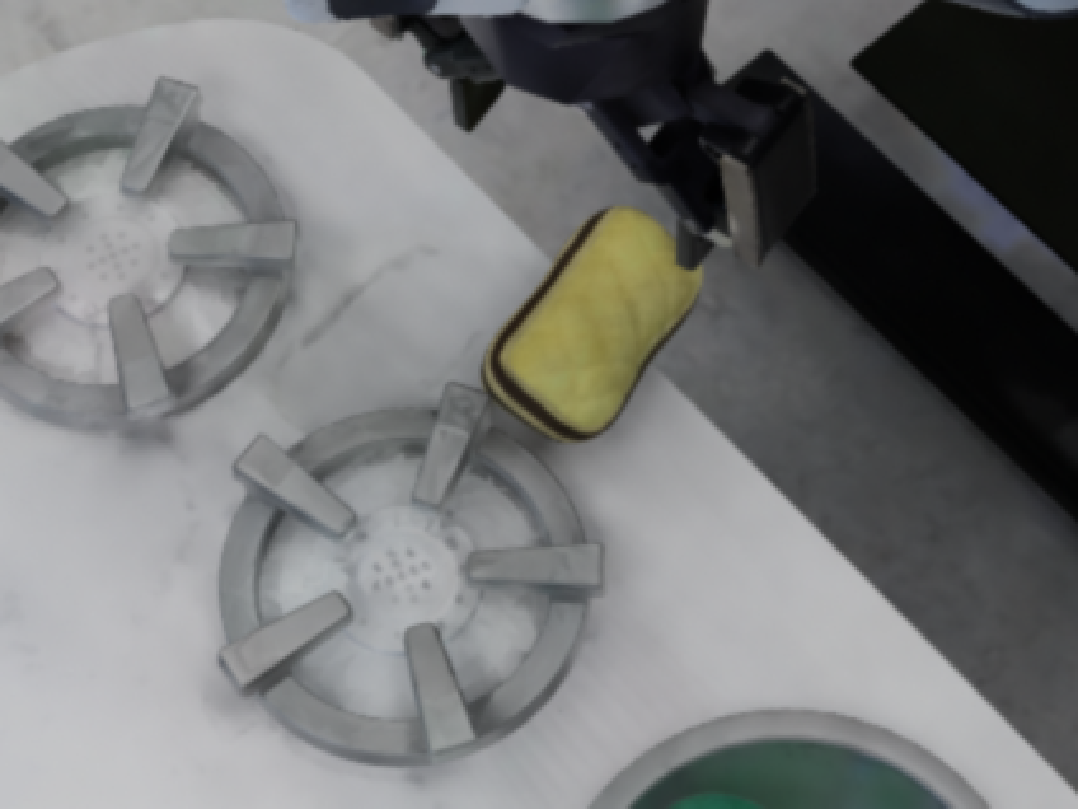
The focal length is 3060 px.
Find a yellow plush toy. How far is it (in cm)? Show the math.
Position in the image: (606, 321)
Edge pixels: (522, 421), (665, 231)
Span in the image = √((665 - 522)² + (421 - 231)²) = 238 px
Actual span ≈ 8.6 cm
Depth = focal length · actual span / span in the image = 3060 · 8.6 / 238 = 110.6 cm
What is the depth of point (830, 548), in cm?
108.3
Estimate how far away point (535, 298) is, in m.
1.085
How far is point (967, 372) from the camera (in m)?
1.560
